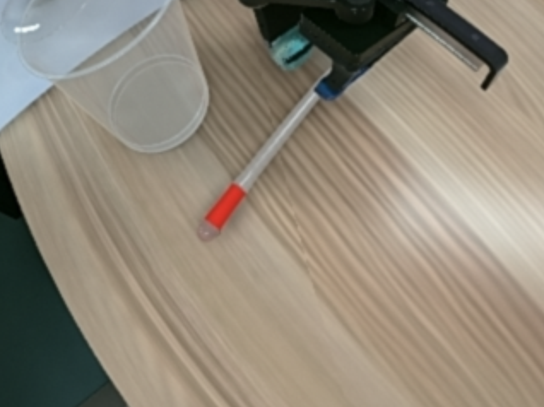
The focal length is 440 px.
When the clear cup at (x=127, y=7) and the spot at (x=24, y=81) are compared by distance to the camera, the closer is the clear cup at (x=127, y=7).
From the viewpoint of this photo, the clear dropper at (x=211, y=228) is 21.4cm away.
The spot at (x=471, y=62) appears at a camera distance of 13.0cm.
By my estimate, the spot at (x=324, y=182) is 22.4cm from the camera.
